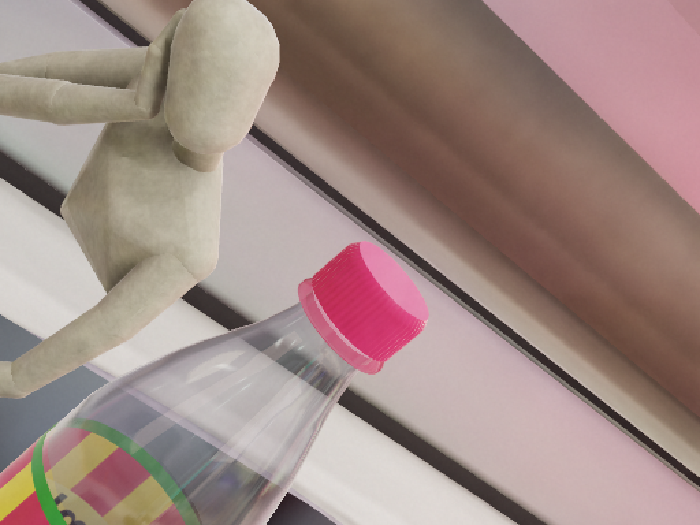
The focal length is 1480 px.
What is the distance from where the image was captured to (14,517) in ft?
1.326

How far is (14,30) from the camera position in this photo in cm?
162.0

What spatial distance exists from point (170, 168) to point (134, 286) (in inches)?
1.85

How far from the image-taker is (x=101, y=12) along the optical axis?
1.652 m

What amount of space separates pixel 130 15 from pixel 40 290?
33.0cm

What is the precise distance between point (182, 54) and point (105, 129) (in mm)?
71

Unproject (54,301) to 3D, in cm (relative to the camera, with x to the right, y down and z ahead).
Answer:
(-32.5, 4.3, 162.7)

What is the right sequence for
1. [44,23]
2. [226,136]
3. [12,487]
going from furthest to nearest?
1. [44,23]
2. [226,136]
3. [12,487]

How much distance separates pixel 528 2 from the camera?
173.9 cm

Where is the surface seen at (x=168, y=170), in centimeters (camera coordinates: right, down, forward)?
(-6.9, -3.5, 56.2)

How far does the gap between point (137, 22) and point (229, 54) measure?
1.209 m

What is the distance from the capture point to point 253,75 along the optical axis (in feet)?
1.704

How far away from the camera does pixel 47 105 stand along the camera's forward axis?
1.849 feet

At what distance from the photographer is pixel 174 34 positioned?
20.86 inches

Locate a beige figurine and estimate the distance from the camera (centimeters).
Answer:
(138,178), 56.1 centimeters

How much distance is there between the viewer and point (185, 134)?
0.529m

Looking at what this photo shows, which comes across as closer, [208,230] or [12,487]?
[12,487]

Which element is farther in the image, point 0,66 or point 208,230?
point 0,66
